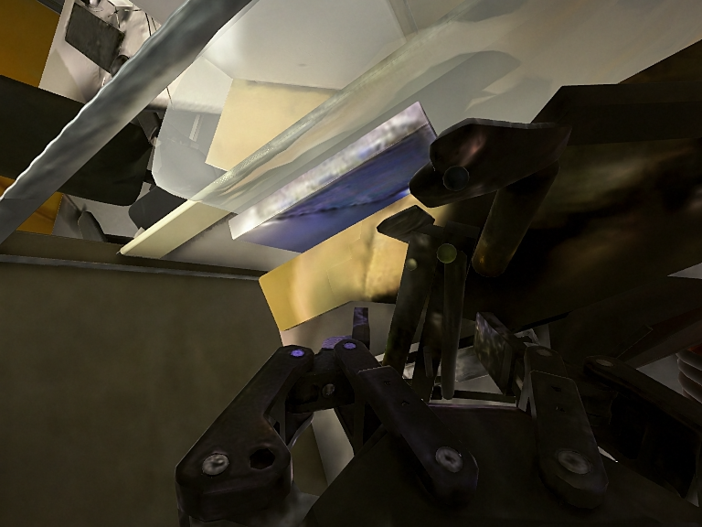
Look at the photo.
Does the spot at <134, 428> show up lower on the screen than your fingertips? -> Yes.
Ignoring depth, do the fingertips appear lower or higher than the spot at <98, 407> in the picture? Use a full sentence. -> The fingertips are higher in the picture.
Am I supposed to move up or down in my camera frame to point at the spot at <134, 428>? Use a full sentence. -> In the wrist camera frame, the gripper points at the spot at <134, 428> by going down.
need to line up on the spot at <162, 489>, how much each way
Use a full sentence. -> The alignment correction needed for the spot at <162, 489> in the gripper's frame is 0.153 meters to the left and 0.115 meters down.
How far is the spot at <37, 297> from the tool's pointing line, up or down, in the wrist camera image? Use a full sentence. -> Aligning the fingers with the spot at <37, 297>, as seen in the wrist camera, takes a vertical move of 0.006 meters up.
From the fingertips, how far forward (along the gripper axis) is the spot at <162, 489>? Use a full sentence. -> Moving straight along its axis, the tool tip reaches the level of the spot at <162, 489> after 0.005 meters.
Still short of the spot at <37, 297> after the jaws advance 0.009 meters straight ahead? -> yes
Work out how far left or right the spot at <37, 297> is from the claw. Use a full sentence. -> To be in line with the spot at <37, 297>, the fingertips should slide 0.217 meters to the left.
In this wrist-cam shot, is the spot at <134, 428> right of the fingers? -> no
